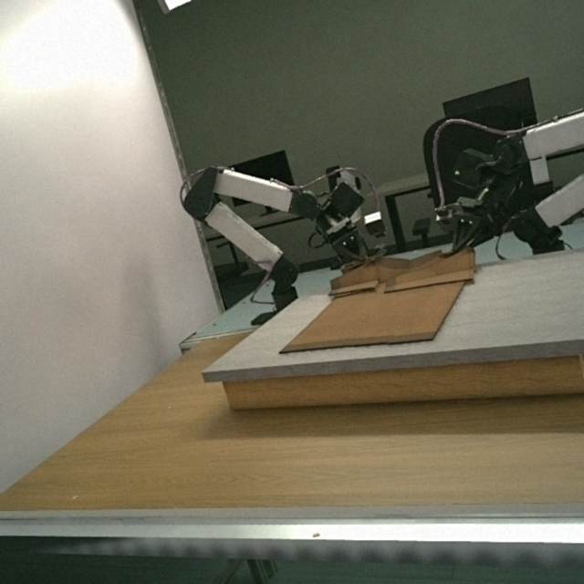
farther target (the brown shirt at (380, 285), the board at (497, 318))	the brown shirt
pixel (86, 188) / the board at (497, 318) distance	1.0 metres
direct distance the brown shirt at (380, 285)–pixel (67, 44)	0.9 metres
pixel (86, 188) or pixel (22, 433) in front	pixel (22, 433)
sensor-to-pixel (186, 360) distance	1.4 metres
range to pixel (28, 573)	2.1 metres
